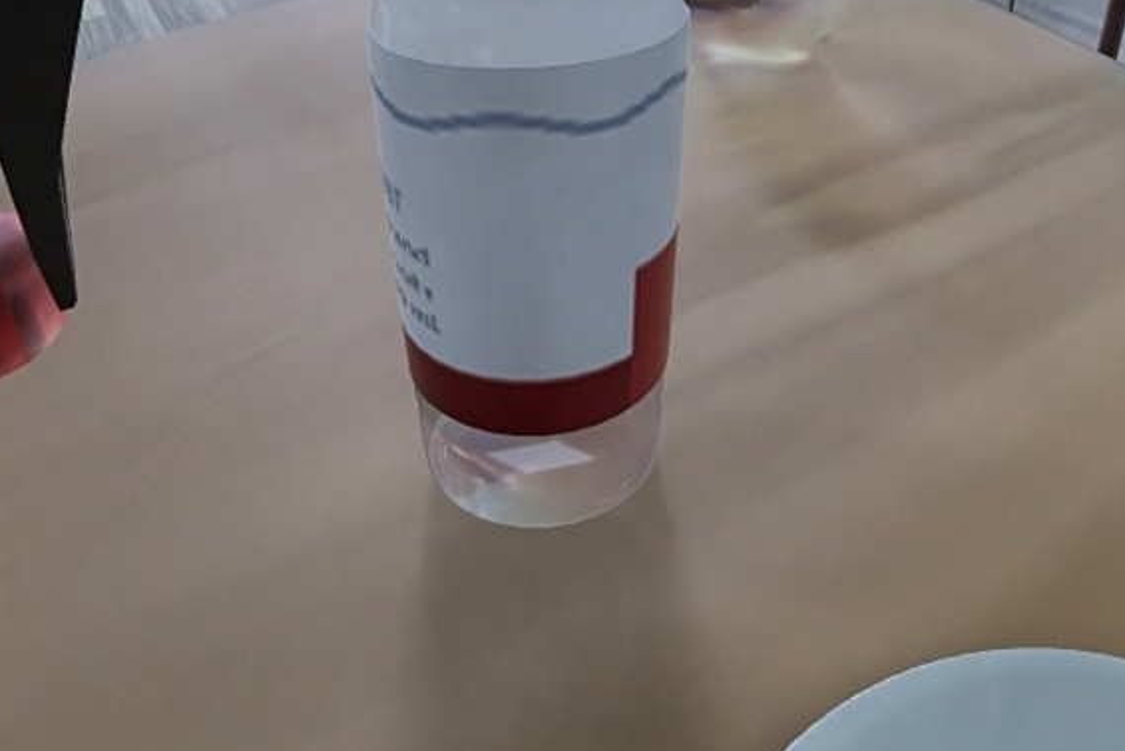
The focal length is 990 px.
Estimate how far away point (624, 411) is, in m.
0.220
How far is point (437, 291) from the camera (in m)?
0.195
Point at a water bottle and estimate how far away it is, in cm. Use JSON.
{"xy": [536, 36], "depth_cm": 15.6}
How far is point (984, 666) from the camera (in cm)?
19.6
